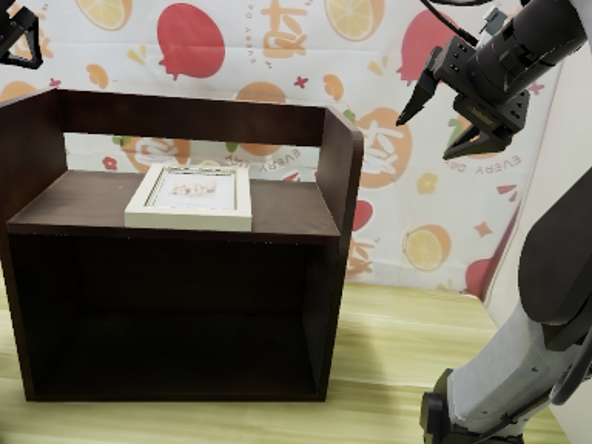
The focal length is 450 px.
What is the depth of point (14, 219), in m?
0.51
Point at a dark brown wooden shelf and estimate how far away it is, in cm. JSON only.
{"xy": [71, 330], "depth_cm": 72.4}
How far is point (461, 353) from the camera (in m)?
0.77
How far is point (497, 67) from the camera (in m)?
0.41
